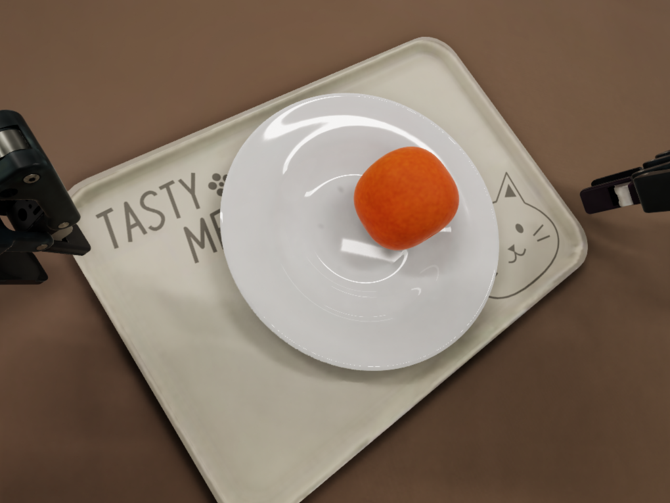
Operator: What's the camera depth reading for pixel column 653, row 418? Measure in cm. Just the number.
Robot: 36.1
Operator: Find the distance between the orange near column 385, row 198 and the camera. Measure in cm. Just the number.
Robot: 27.7
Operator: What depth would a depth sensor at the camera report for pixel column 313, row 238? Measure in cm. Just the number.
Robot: 32.1
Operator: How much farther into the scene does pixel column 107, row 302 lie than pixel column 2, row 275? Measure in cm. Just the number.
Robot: 5.8
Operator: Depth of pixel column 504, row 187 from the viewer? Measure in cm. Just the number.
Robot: 38.6
